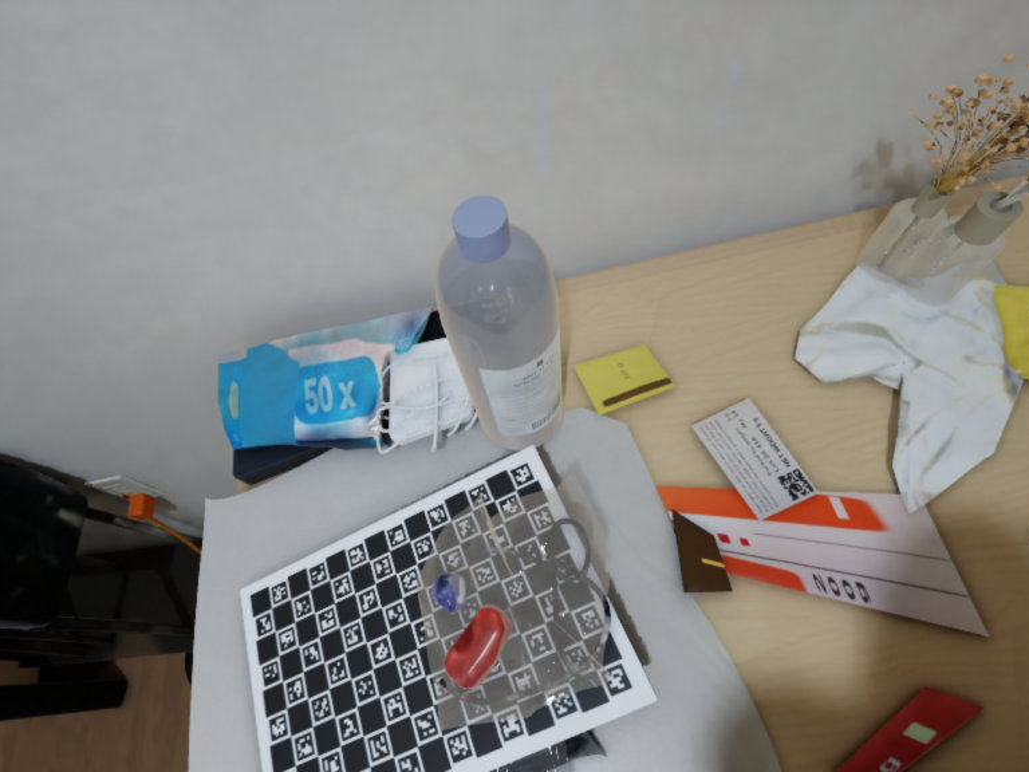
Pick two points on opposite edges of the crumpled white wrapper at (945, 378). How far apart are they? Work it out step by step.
Real span ≈ 18.2 cm
Endpoints: (868, 274), (995, 447)
Apparent span = √((995 - 868)² + (447 - 274)²) = 215 px
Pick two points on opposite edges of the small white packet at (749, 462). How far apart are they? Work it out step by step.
Real span ≈ 5.7 cm
Endpoints: (729, 478), (780, 440)
Apparent span = √((780 - 729)² + (478 - 440)²) = 64 px
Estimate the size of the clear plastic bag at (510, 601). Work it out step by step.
Real span ≈ 14.4 cm
Endpoints: (422, 616), (609, 585)
Apparent span = √((609 - 422)² + (616 - 585)²) = 190 px
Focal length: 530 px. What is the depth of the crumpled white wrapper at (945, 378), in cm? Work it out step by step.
Distance = focal length · real span / apparent span = 530 · 18.2 / 215 = 44.9 cm
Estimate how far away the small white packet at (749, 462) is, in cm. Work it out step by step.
Distance = focal length · real span / apparent span = 530 · 5.7 / 64 = 47.2 cm
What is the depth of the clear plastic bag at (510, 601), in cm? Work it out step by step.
Distance = focal length · real span / apparent span = 530 · 14.4 / 190 = 40.2 cm
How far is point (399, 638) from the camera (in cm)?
41.6
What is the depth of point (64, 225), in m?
0.44
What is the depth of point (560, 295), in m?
0.58
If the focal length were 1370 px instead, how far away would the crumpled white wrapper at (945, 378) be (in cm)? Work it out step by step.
Distance = focal length · real span / apparent span = 1370 · 18.2 / 215 = 116.0 cm
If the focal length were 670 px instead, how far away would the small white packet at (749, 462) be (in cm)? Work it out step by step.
Distance = focal length · real span / apparent span = 670 · 5.7 / 64 = 59.7 cm
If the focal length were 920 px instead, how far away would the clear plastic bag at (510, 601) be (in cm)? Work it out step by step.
Distance = focal length · real span / apparent span = 920 · 14.4 / 190 = 69.7 cm
